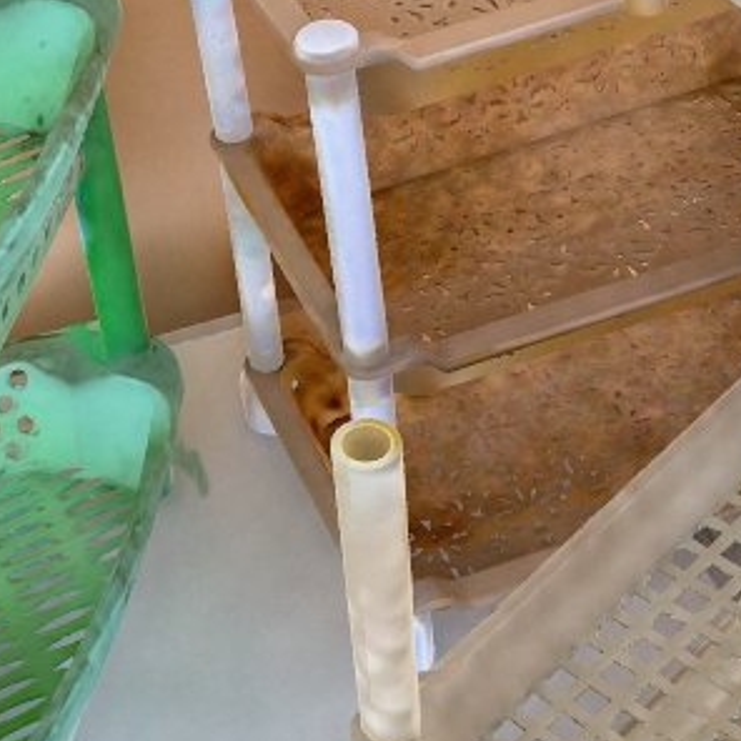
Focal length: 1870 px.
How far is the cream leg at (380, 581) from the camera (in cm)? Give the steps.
Physical span ~ 1.9 cm
Opposite edges: (345, 584), (410, 579)
Span in the image = sqrt((410 - 345)**2 + (584 - 579)**2) = 65 px
Distance from the camera = focal length * physical span / span in the image = 1870 * 1.9 / 65 = 54.7 cm
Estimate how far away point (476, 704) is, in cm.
64.2
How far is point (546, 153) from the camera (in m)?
0.897
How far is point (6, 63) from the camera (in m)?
0.797
